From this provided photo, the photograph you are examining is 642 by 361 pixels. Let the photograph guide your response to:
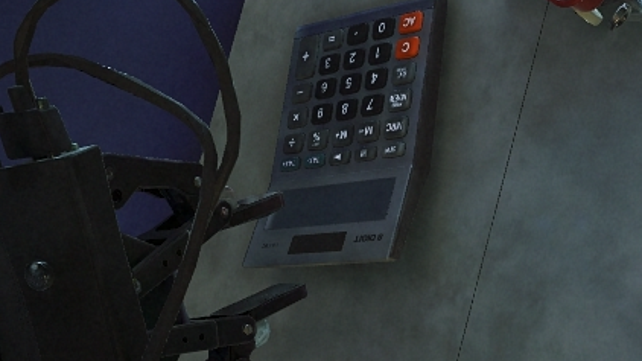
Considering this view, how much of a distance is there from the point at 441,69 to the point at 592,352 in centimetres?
17.2

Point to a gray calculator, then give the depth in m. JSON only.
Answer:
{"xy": [352, 121], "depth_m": 0.669}

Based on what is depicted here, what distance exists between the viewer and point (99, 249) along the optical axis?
431 mm

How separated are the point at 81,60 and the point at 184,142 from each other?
13.43 inches

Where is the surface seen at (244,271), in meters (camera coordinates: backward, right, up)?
(-0.720, -0.042, -0.050)

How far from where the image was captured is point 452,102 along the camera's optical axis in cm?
64.6

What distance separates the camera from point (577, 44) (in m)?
0.602

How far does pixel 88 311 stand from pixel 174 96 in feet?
1.232

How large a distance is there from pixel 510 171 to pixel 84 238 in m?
0.248

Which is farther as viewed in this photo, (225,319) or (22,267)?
(225,319)

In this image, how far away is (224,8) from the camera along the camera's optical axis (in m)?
0.817

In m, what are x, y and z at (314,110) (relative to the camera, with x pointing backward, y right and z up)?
(-0.689, -0.004, 0.037)

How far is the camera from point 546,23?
2.026 feet

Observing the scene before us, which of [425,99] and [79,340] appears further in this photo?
[425,99]

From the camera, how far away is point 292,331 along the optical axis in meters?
0.682

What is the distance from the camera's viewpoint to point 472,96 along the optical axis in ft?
2.093

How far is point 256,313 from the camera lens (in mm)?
597

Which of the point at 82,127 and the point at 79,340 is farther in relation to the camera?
the point at 82,127
